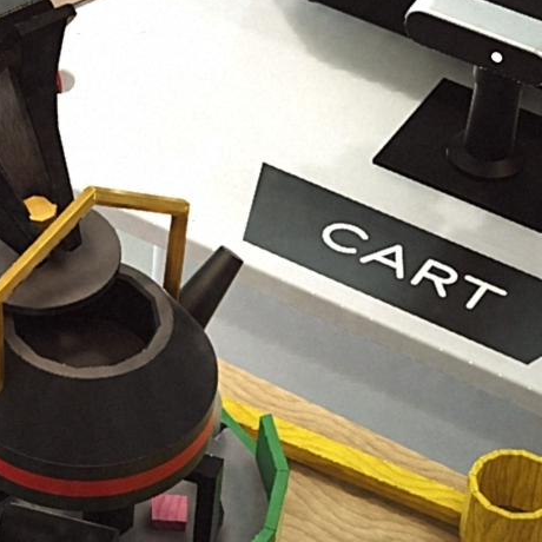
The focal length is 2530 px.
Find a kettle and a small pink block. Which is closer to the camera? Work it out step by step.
Kettle: pixel (39, 396), depth ≈ 89.9 cm
Small pink block: pixel (165, 509), depth ≈ 98.9 cm
Compare the depths: 89.9 < 98.9
Closer to the camera: kettle
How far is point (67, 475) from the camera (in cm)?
90.2
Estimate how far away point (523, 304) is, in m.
1.26
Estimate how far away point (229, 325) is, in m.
1.53
